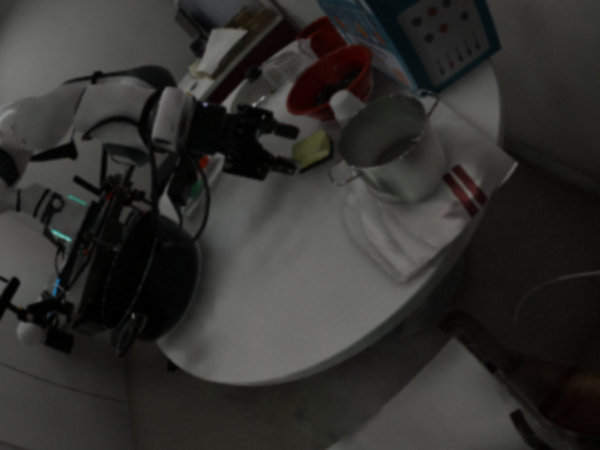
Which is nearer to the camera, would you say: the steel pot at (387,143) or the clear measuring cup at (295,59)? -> The steel pot
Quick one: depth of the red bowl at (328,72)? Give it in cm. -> About 46.8 cm
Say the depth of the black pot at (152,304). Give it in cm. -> About 39.1 cm
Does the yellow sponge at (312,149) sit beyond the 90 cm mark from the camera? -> No
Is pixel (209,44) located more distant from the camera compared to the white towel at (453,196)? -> Yes
